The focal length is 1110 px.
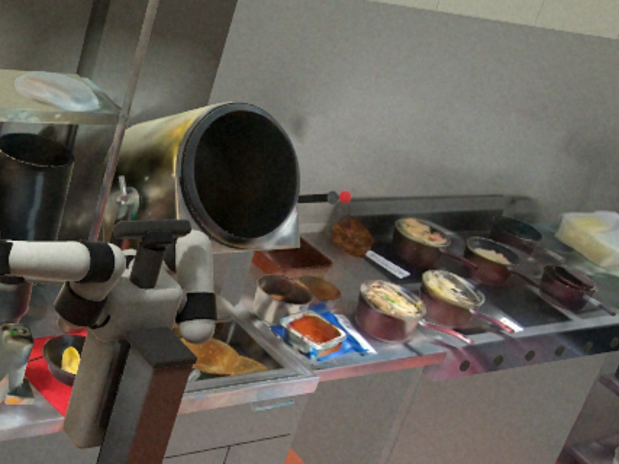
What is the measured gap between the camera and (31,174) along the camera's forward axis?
119.46 inches

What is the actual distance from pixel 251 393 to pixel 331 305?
0.649 m

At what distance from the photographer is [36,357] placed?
2.920 meters

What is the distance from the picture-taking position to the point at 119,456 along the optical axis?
7.893 feet

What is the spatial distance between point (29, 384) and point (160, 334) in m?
0.562

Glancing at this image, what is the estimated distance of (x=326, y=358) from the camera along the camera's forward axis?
133.87 inches

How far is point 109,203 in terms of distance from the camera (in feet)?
10.641

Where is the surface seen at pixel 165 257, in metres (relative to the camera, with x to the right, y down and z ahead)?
(-0.331, 0.058, 2.566)

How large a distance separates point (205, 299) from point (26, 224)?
840mm

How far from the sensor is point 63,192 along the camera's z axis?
3.132 m

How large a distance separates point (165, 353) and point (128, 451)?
0.238 m

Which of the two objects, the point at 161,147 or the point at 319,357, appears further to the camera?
the point at 319,357

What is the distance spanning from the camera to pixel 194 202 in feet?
9.768

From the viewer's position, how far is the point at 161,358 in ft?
7.562

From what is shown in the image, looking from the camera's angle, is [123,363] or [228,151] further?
[228,151]

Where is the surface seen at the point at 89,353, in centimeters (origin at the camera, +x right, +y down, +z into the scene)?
(-48.1, 26.4, 242.6)

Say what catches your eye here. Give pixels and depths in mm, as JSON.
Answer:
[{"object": "maroon pot", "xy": [392, 332], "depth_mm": 3620}, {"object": "translucent lid", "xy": [76, 96], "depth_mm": 2935}]

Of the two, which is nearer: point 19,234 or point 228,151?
point 19,234
